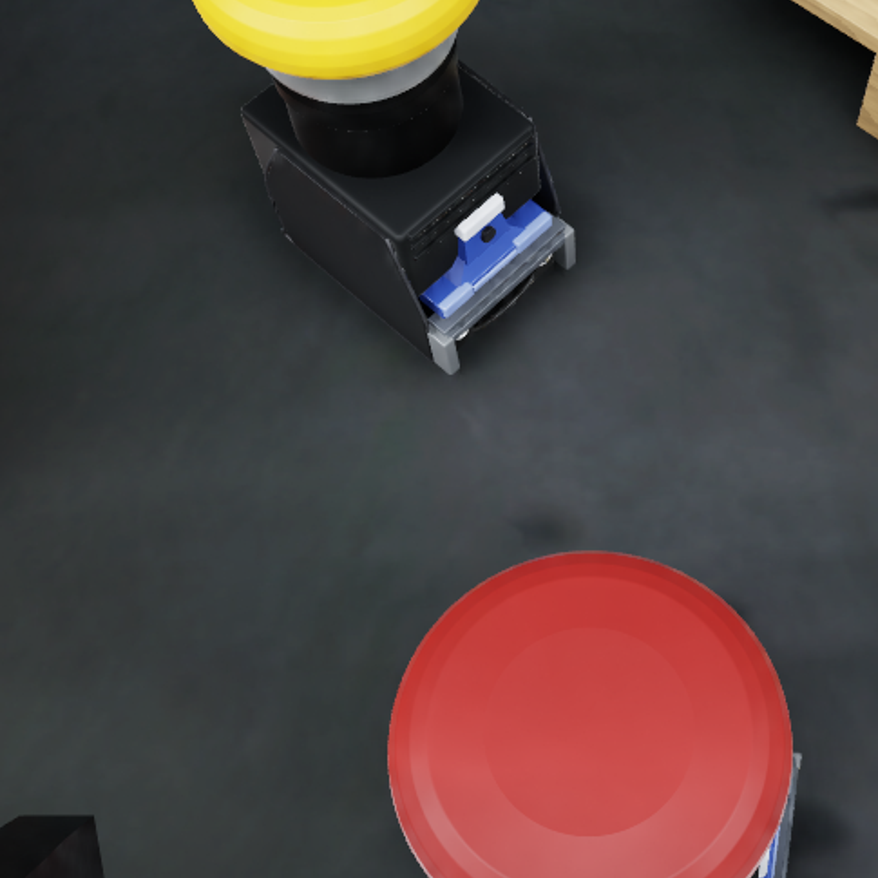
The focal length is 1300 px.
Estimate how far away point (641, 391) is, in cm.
21.7
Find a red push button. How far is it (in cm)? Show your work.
Pixel: (522, 705)
Edges: (389, 733), (796, 780)
Size in pixels = sqrt((796 - 389)^2 + (780 - 733)^2) = 410 px
Actual size: about 3.9 cm
Distance from the camera = focal length * actual size / size in pixels = 1300 * 3.9 / 410 = 12.4 cm
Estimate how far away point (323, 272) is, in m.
0.226
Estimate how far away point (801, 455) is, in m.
0.212
